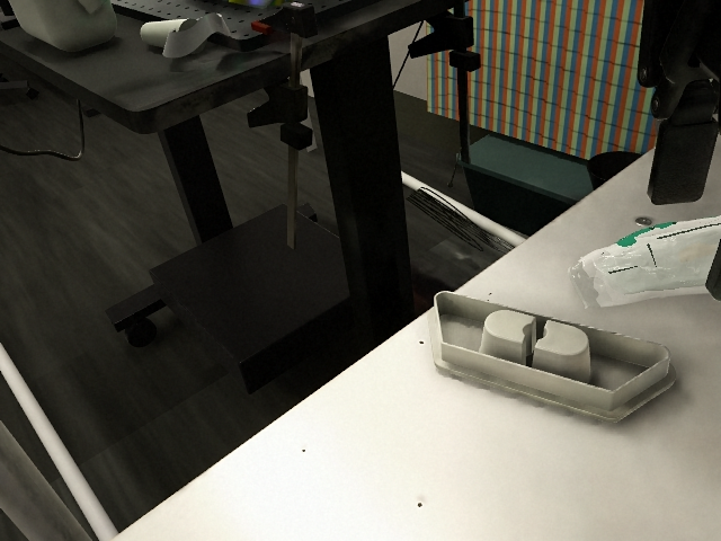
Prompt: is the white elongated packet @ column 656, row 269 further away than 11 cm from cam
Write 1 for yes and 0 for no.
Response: 1

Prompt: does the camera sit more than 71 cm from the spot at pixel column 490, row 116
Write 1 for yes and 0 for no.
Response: 1

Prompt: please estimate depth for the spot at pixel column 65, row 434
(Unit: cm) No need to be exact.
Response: 136 cm

